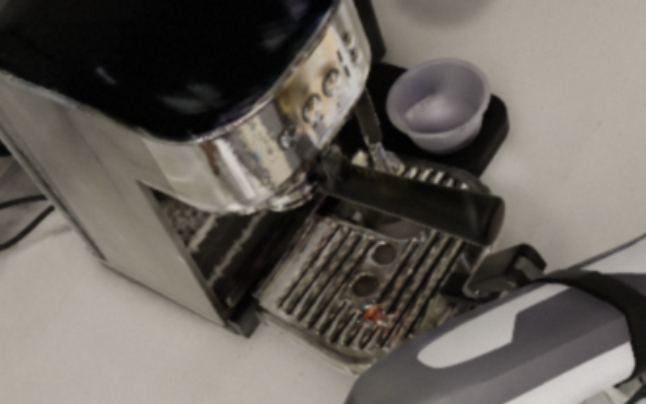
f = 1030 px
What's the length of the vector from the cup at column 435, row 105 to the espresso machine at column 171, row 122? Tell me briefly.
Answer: Somewhere around 36.8 centimeters.
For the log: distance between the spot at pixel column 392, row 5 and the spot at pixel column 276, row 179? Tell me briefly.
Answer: Looks like 45.1 centimeters.
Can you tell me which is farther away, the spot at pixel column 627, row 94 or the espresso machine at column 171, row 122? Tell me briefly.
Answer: The more distant is the spot at pixel column 627, row 94.
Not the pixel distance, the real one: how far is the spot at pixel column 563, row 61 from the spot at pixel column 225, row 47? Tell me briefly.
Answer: My estimate is 42.0 centimeters.
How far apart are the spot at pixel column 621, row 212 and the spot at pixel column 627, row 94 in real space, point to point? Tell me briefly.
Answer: Best guess: 11.9 centimeters.
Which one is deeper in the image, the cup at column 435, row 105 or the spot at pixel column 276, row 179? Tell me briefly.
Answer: The cup at column 435, row 105.
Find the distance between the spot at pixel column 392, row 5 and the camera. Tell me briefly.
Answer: It's 102.0 centimeters away.
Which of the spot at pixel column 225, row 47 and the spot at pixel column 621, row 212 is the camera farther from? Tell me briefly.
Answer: The spot at pixel column 621, row 212 is more distant.
